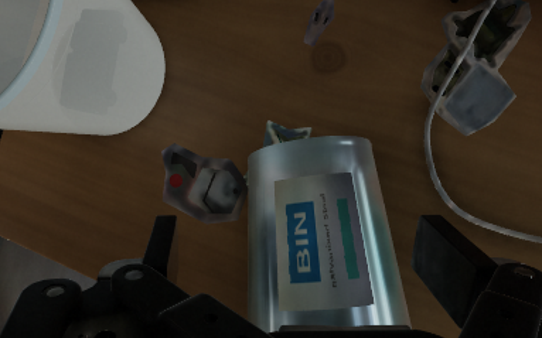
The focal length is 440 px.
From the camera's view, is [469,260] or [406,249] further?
[406,249]

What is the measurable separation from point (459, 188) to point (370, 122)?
0.204ft

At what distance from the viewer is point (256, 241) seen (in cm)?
21.2

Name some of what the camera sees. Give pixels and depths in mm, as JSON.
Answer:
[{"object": "white cable", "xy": [481, 222], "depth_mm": 240}]

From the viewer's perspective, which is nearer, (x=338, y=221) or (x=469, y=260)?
(x=469, y=260)

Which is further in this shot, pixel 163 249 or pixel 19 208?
pixel 19 208

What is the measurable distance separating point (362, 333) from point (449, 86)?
202 mm

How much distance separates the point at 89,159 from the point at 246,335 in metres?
0.246

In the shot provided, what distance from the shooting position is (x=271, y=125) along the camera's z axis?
27.5 cm

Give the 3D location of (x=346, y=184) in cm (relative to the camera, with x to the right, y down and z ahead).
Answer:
(3.3, 0.8, 20.3)

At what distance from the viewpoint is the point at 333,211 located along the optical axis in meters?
0.198

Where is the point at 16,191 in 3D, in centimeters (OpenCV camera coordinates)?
(-18.5, 1.6, 29.8)

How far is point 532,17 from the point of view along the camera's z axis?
0.849 ft

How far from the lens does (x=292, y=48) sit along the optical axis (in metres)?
0.276

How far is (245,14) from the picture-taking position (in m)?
0.281

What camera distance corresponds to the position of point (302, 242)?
0.196m

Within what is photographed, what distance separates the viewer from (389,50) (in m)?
0.268

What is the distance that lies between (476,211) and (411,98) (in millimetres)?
73
